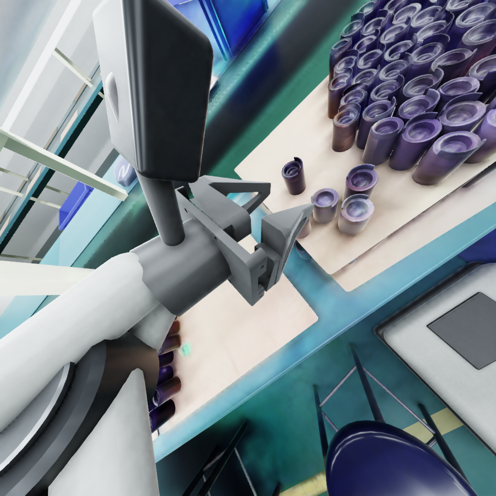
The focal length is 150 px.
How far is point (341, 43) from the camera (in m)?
0.239
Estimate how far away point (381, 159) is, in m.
0.199
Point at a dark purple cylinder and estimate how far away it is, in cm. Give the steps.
Pixel: (387, 127)
Endpoints: (368, 134), (394, 146)
Size in the image = sqrt((394 - 368)^2 + (146 - 134)^2) = 29 px
True size: about 3.5 cm
Distance = focal length * true size / size in the image = 150 * 3.5 / 29 = 18.1 cm
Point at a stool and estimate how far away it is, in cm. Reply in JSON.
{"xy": [406, 460], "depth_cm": 34.5}
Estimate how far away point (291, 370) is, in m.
0.860
